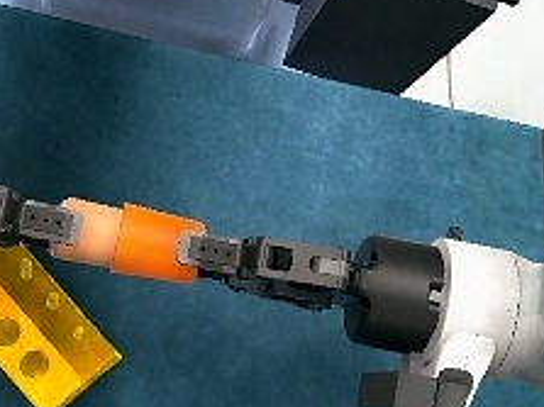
Weighing the spot at pixel (320, 220) against the orange cup located at (137, 232) for camera distance, the nearer is the orange cup located at (137, 232).
Weighing the spot at pixel (176, 184) against the spot at pixel (372, 35) for camera distance, the nearer is the spot at pixel (176, 184).
Judging by eye, the spot at pixel (18, 74) is 93.9 centimetres from the camera.
In this image, the depth of the spot at pixel (213, 67) is roughly 97.1 centimetres.
The camera depth at the spot at pixel (359, 93) is 99.2 centimetres.
